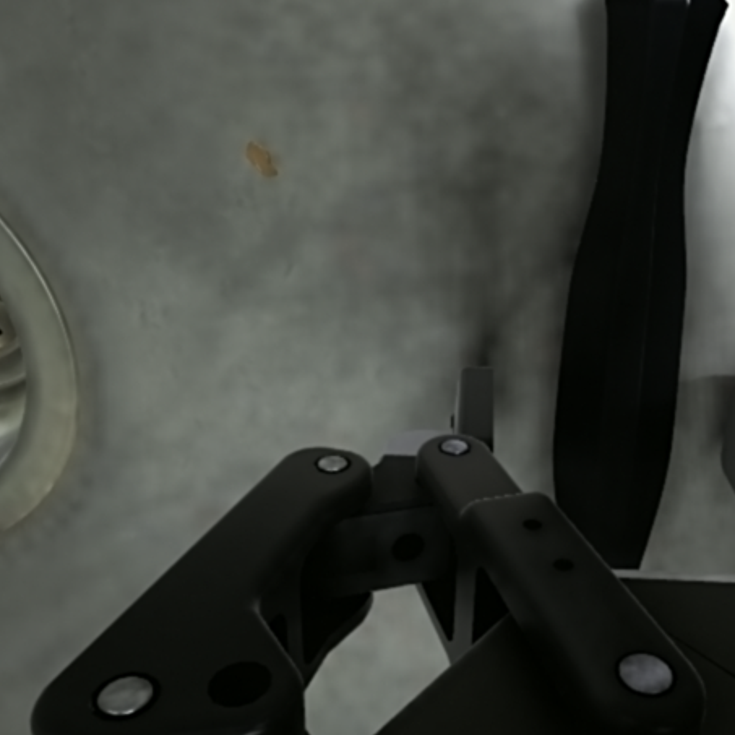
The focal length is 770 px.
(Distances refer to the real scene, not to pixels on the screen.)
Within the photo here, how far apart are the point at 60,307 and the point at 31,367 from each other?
0.017 m

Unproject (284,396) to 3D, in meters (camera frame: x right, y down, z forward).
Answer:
(-0.016, 0.007, 0.183)

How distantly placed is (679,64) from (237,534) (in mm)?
107

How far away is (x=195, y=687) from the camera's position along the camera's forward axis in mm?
78

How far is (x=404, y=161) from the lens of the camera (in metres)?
0.157

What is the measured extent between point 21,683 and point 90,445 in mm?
78

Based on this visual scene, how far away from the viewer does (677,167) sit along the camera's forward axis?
139 mm

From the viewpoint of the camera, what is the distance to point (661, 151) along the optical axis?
0.137m

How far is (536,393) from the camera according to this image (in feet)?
0.558

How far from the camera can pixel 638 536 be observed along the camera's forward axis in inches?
6.27

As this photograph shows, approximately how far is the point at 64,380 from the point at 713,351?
147 mm

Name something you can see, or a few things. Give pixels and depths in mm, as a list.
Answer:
- black kitchen utensil [610, 333]: 148 mm

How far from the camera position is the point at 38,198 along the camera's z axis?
17.5 centimetres

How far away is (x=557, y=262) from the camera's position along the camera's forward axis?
0.519 ft

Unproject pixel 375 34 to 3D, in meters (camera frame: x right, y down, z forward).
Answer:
(0.003, -0.062, 0.149)
